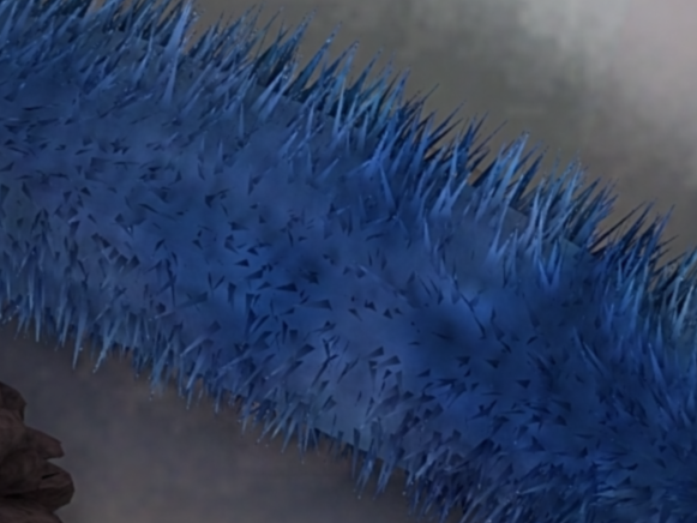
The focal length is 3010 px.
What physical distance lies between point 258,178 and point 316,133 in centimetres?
2.1

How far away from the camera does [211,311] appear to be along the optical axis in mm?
605

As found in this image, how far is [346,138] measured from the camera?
0.617m

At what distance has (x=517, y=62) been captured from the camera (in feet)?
2.261

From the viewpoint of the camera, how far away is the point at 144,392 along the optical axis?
64.5cm

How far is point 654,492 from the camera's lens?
1.852ft

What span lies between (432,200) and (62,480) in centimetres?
9.2

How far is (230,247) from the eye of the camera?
1.953 feet

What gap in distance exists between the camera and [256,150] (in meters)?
0.607

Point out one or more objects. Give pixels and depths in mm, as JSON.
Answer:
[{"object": "blue feather duster", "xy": [154, 146], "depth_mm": 605}]

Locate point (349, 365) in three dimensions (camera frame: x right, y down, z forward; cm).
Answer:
(0.0, 2.0, 59.4)

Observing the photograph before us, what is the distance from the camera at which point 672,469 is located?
1.847 ft

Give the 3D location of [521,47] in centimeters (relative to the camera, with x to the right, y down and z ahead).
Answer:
(4.0, -4.9, 68.7)
